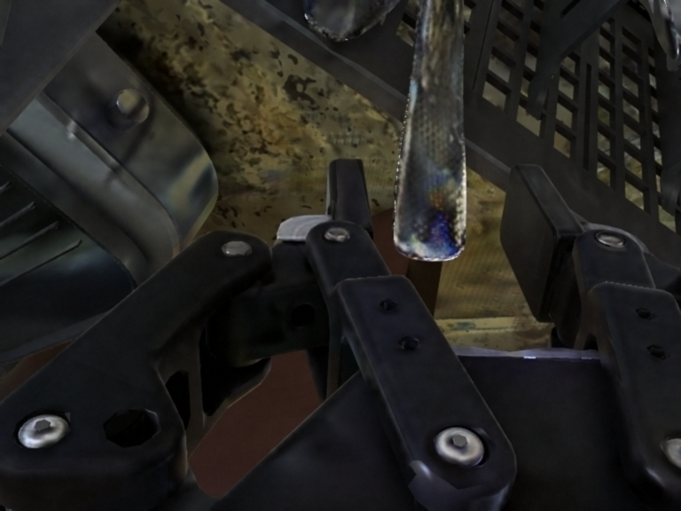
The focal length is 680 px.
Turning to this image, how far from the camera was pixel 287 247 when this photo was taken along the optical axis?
12.9 cm

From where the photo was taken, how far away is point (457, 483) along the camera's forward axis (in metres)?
0.07

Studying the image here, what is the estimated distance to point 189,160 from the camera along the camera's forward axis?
0.35m

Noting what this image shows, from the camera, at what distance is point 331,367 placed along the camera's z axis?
11.1 centimetres

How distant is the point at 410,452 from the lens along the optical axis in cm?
7.4

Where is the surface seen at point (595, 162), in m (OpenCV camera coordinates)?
(0.077, -0.028, 0.204)

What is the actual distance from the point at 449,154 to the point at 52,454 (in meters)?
0.12

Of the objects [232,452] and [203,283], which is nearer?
[203,283]

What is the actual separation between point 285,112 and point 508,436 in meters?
0.30

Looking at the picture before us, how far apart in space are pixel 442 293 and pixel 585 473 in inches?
14.43

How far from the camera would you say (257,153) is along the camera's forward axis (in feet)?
1.29

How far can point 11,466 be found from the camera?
76 mm

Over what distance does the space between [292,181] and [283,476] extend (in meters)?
0.33

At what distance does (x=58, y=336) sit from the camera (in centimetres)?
41.6

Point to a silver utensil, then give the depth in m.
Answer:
(428, 184), 0.167 m

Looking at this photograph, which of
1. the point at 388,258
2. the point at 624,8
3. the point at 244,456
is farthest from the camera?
the point at 388,258

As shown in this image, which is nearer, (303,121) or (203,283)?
(203,283)

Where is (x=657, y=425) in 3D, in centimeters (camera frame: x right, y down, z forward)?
(3.6, 2.0, 7.8)
